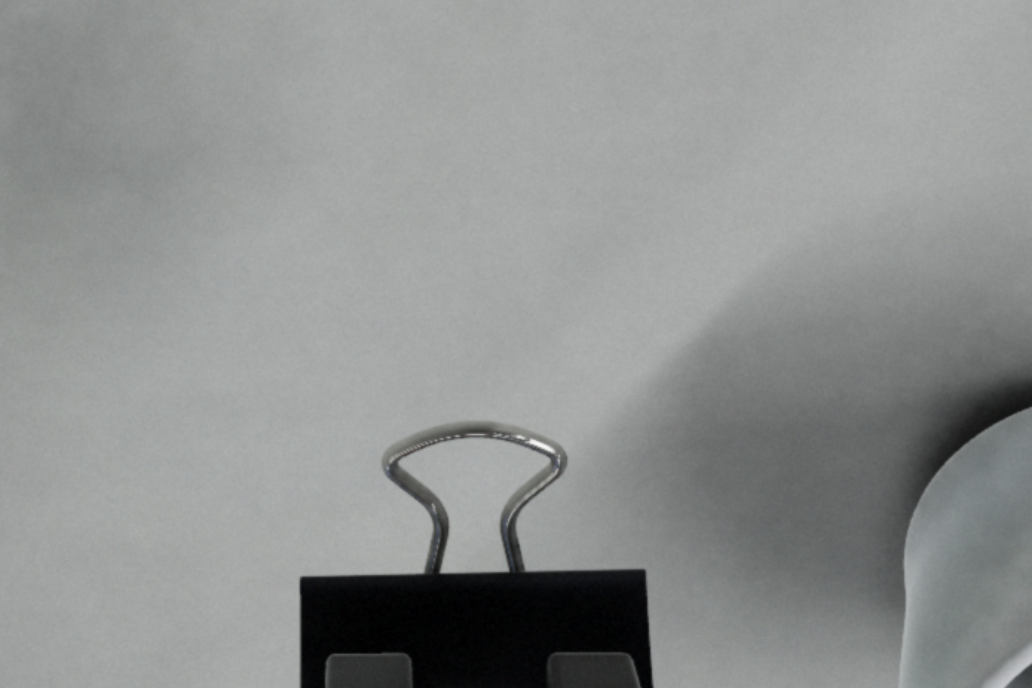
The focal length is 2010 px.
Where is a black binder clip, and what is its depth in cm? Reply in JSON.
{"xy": [447, 624], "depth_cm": 18.6}
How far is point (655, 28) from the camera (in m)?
0.233
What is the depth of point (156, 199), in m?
0.244
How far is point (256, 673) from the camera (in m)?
0.285
